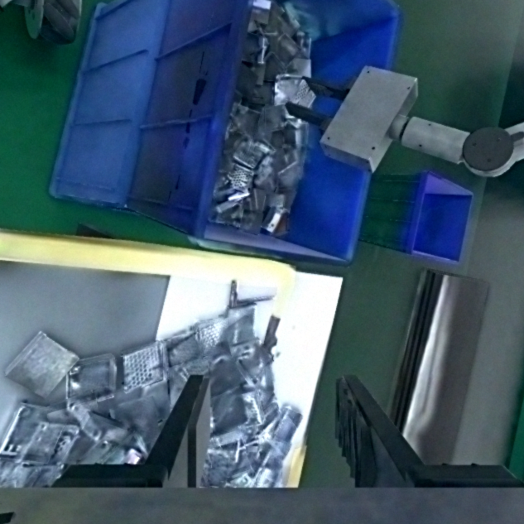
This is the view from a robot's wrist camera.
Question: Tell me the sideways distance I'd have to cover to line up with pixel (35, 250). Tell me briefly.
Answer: 0.201m left.

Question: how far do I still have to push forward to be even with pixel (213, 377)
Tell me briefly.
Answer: Looks like 0.285m.

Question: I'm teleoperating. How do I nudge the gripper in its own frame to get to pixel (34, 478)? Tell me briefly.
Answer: You'd move 0.204m left, 0.141m down and 0.175m forward.

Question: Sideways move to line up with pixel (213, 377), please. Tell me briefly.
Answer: Just about 0.056m left.

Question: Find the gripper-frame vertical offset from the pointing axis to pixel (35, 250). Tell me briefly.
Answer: Move the gripper 0.062m up.

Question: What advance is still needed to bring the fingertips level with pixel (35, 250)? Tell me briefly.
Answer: Approx. 0.168m.

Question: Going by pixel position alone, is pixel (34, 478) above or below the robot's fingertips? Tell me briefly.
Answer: In the image, pixel (34, 478) is below the robot's fingertips.

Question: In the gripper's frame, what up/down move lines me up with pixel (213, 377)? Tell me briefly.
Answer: Move 0.091m down.

